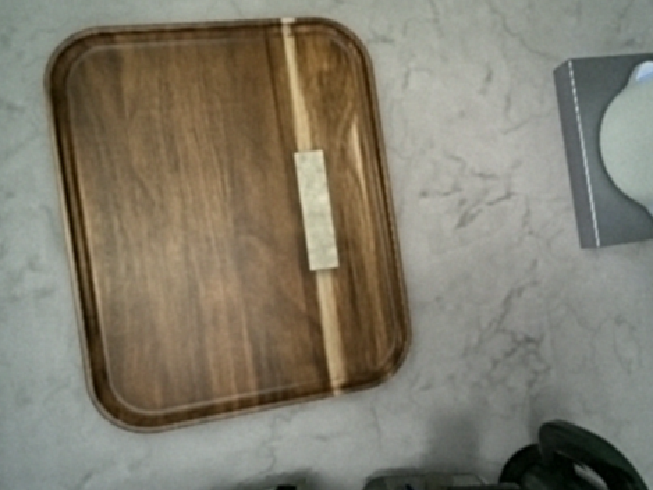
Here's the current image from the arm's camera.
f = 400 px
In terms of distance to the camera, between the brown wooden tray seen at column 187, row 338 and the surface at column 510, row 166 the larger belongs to the surface at column 510, row 166.
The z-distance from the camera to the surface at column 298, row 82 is 43.0 cm.
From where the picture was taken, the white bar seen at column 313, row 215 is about 41.2 cm away.
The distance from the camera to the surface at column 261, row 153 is 42.0 cm.
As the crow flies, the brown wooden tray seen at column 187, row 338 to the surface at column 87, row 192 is 17.3 cm.
